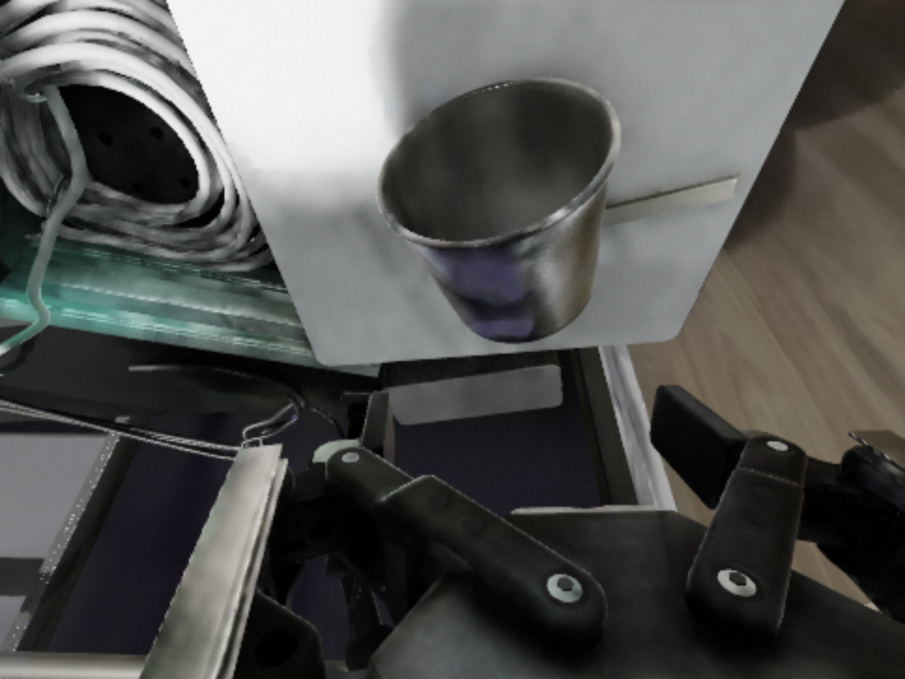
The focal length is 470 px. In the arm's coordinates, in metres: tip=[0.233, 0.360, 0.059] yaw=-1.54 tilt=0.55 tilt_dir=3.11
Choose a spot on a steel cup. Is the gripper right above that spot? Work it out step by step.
Steel cup: pixel (530, 156)
Where the gripper would land: (498, 262)
Error right in the picture ≈ 0.006 m
Error up in the picture ≈ 0.054 m
Picture right, in the arm's axes = (cos(yaw), sin(yaw)) = (cos(-1.54), sin(-1.54)) = (0.031, -1.000)
Picture up, in the arm's axes = (-sin(yaw), cos(yaw)) = (1.000, 0.031)
Move = error right · picture right + error up · picture up = 0.006 · (0.031, -1.000) + 0.054 · (1.000, 0.031) = (0.054, -0.004) m
Target = tip + move = (0.233, 0.360) + (0.054, -0.004) = (0.287, 0.356) m
Distance to move = √(0.054² + (-0.004)²) = 0.054 m
Lined up (within 0.02 m)? 0.054 ≥ 0.02, so no
